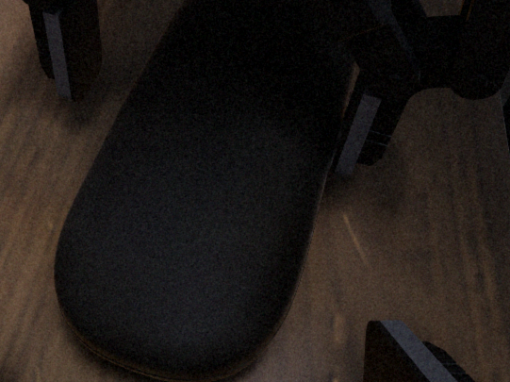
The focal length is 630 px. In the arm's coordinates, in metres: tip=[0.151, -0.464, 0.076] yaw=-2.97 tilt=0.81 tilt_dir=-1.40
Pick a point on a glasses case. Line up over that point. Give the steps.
Glasses case: at (232, 106)
Spot straight below the gripper: (181, 360)
Error right in the image ~ 0.016 m
Error up in the image ~ 0.076 m
Image right, in the arm's axes = (cos(yaw), sin(yaw)) = (cos(-2.97), sin(-2.97)) = (-0.985, -0.171)
Image up, in the arm's axes = (-sin(yaw), cos(yaw)) = (0.171, -0.985)
Move = error right * image right + error up * image up = 0.016 * (-0.985, -0.171) + 0.076 * (0.171, -0.985) = (-0.003, -0.078) m
New position = tip + move = (0.151, -0.464) + (-0.003, -0.078) = (0.148, -0.542) m
Length of the move = sqrt((-0.003)**2 + (-0.078)**2) = 0.078 m
Lined up before the move (within 0.02 m)? 0.078 >= 0.02, so no
